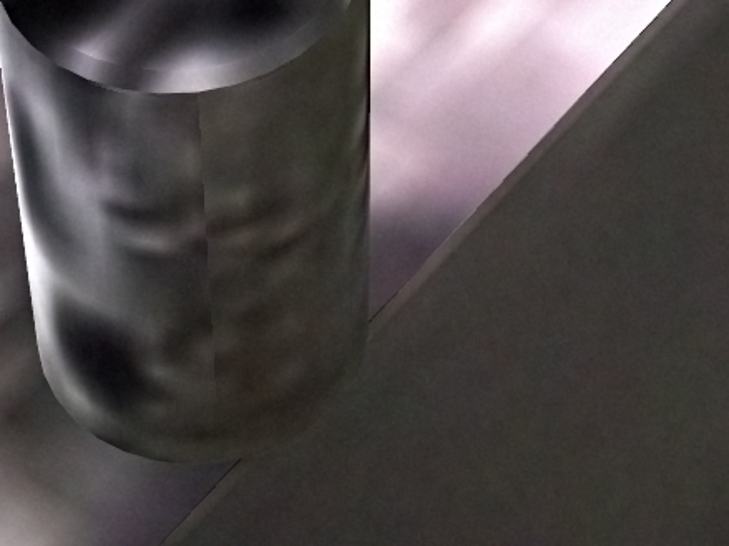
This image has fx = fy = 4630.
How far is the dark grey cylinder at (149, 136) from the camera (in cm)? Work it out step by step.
Physical size: about 4.1 cm
Edges: (9, 136), (370, 136)
Apparent size = 370 - 9 = 361 px
Distance = focal length * physical size / apparent size = 4630 * 4.1 / 361 = 52.6 cm
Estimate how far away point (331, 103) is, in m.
0.52
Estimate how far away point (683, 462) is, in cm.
70.3
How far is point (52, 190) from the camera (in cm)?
52.6
